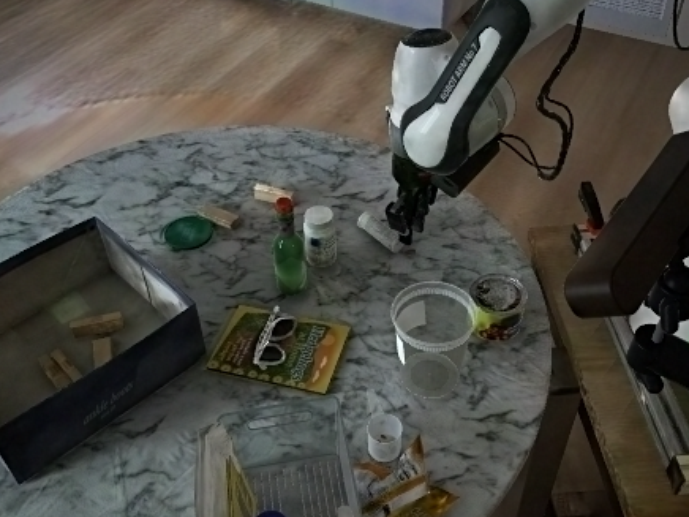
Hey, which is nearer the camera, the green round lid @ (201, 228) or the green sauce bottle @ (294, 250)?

the green sauce bottle

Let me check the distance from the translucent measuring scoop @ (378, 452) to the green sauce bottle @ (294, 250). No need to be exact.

34 cm

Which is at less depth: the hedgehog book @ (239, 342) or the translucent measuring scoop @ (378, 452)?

the translucent measuring scoop

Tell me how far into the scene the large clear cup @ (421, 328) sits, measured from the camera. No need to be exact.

112 cm

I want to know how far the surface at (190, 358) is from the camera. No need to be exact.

113 cm

